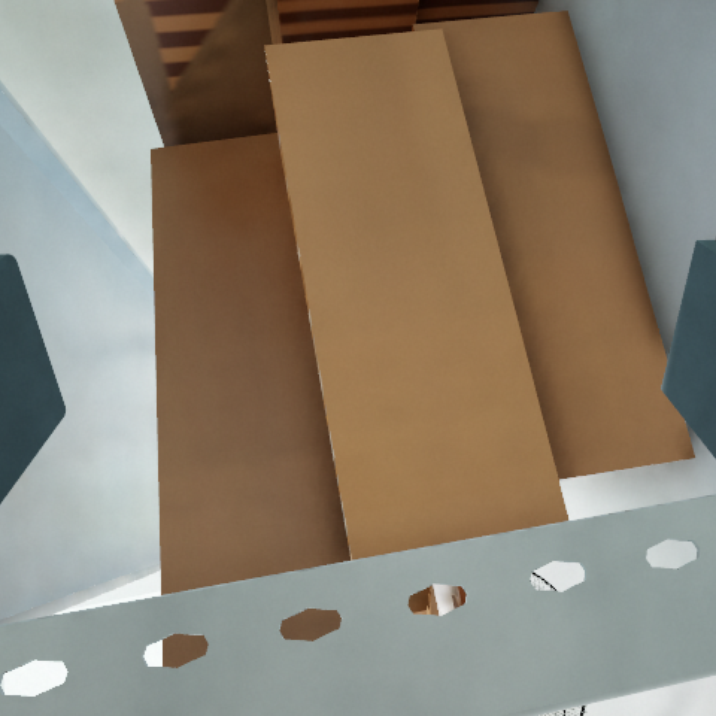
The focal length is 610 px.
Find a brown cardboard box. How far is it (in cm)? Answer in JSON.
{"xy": [403, 370], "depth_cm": 18.7}
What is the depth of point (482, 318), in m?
0.194
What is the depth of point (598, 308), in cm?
22.5
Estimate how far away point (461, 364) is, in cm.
18.9
